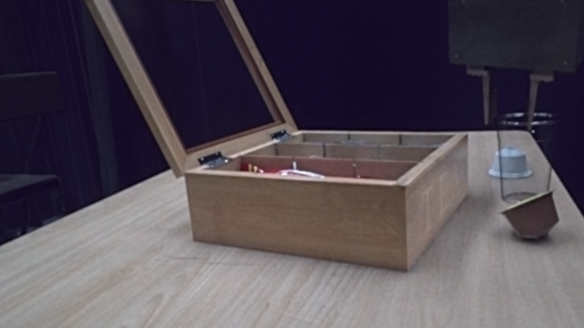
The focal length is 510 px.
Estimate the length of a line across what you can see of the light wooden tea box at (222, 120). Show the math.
Physical size ≈ 35.6 cm
Edge pixels: (110, 51), (426, 246)
Size in the image = √((426 - 110)² + (246 - 51)²) = 371 px
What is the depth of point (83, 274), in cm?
45.8
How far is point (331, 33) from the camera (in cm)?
192.8
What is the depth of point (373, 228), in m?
0.419
